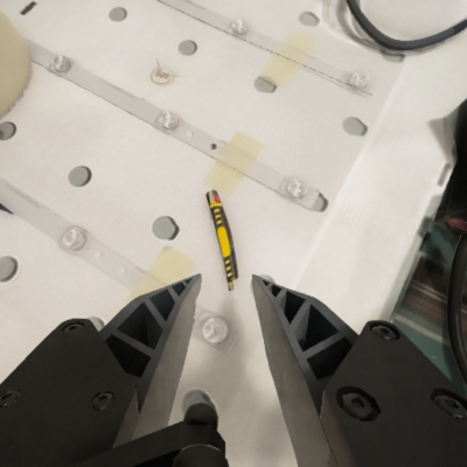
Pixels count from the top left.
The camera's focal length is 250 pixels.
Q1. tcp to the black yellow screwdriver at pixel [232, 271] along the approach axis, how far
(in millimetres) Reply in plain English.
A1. The approach-axis offset between the TCP and the black yellow screwdriver at pixel [232, 271] is 36 millimetres.

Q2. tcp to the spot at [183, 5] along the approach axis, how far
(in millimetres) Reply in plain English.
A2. The approach-axis offset between the TCP and the spot at [183, 5] is 171 millimetres.

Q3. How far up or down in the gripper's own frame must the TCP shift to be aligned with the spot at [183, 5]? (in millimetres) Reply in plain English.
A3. For the arm to point straight at the spot at [183, 5], its up/down shift in the gripper's frame is 183 millimetres up.

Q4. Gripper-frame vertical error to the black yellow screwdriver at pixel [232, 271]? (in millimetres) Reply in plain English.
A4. For the arm to point straight at the black yellow screwdriver at pixel [232, 271], its up/down shift in the tool frame is 14 millimetres down.

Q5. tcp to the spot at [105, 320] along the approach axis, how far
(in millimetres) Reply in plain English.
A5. The approach-axis offset between the TCP and the spot at [105, 320] is 26 millimetres.

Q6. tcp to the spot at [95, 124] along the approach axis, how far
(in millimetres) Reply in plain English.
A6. The approach-axis offset between the TCP and the spot at [95, 124] is 104 millimetres.

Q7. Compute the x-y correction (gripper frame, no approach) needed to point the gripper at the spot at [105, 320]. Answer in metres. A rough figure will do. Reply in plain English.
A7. The sideways and vertical offset from the gripper's axis to the spot at [105, 320] is 0.08 metres to the left and 0.04 metres down.

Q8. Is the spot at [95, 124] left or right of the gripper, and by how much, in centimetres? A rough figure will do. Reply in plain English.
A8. The lateral move that lines the hand up with the spot at [95, 124] is 10 centimetres to the left.

